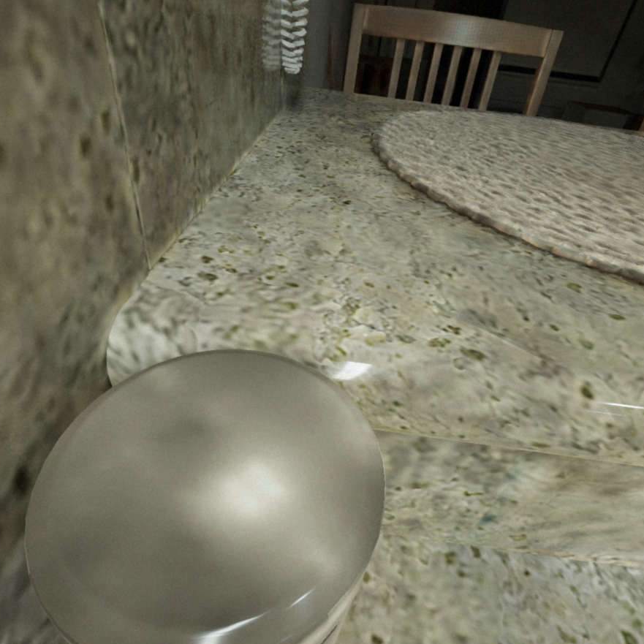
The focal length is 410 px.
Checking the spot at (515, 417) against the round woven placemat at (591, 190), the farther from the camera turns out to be the round woven placemat at (591, 190).
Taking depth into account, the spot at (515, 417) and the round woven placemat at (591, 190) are 0.219 meters apart.
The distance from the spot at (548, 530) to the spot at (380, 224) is 0.162 meters.
